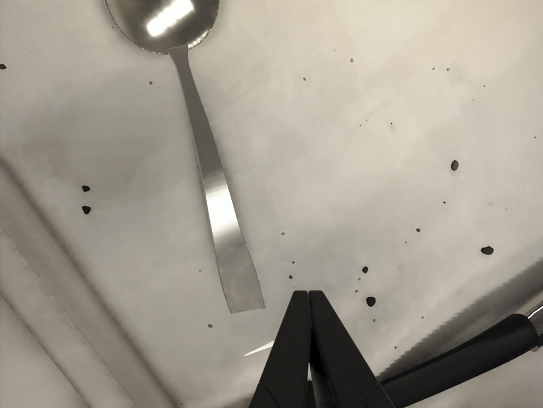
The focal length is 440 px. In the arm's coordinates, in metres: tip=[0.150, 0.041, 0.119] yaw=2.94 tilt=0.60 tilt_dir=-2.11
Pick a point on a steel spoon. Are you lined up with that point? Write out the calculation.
Steel spoon: at (177, 24)
Spot straight below the gripper: (266, 259)
Offset right in the picture ≈ -0.035 m
Offset up in the picture ≈ 0.091 m
Picture right, in the arm's axes = (cos(yaw), sin(yaw)) = (cos(2.94), sin(2.94)) = (-0.980, 0.200)
Picture up, in the arm's axes = (-sin(yaw), cos(yaw)) = (-0.200, -0.980)
Move = offset right * picture right + offset up * picture up = -0.035 * (-0.980, 0.200) + 0.091 * (-0.200, -0.980) = (0.016, -0.096) m
Target = tip + move = (0.150, 0.041) + (0.016, -0.096) = (0.166, -0.055) m
Distance to move = sqrt(0.016^2 + (-0.096)^2) = 0.097 m
Lined up (within 0.02 m)? 0.097 >= 0.02, so no
